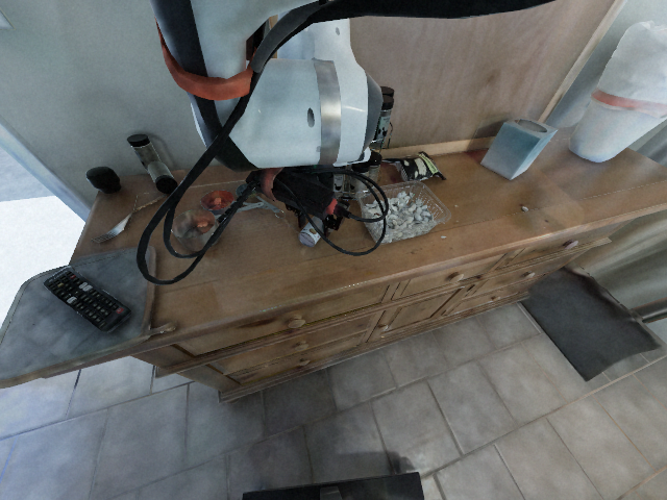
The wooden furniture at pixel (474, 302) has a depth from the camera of 114.7 centimetres.
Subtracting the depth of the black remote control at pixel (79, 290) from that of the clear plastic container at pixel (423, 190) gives 17.3 centimetres.
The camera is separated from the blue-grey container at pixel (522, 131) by 63.7 centimetres.
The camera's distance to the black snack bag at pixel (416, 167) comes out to 63.9 centimetres.
